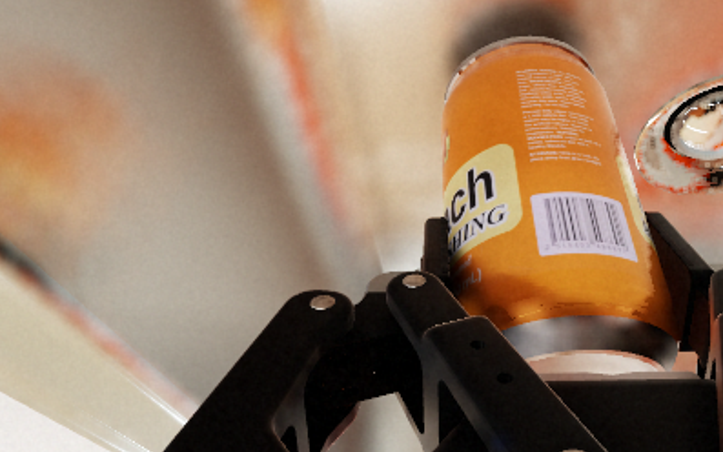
Q: The spot at pixel (634,97) is how far from the camera?
(A) 29 centimeters (B) 20 centimeters
A: B
Q: The spot at pixel (414,338) is how far from the camera?
(A) 19 centimeters (B) 6 centimeters (C) 33 centimeters (D) 11 centimeters
A: D
Q: The spot at pixel (139,287) is how far from the camera?
(A) 26 centimeters (B) 13 centimeters
A: B
Q: The spot at pixel (600,401) is how far from the camera?
(A) 4 centimeters (B) 6 centimeters (C) 9 centimeters (D) 3 centimeters
A: C
Q: The spot at pixel (698,70) is how far from the camera?
(A) 87 centimeters (B) 19 centimeters (C) 41 centimeters
A: B
Q: The spot at pixel (518,22) is how far from the camera?
(A) 18 centimeters (B) 2 centimeters (C) 9 centimeters (D) 5 centimeters
A: A
Q: How much distance separates the camera from the spot at pixel (465,369)?
(A) 38 centimeters (B) 18 centimeters (C) 9 centimeters
A: C
Q: Distance between the spot at pixel (634,97) and the spot at pixel (139,287) please
(A) 36 centimeters (B) 18 centimeters
A: B
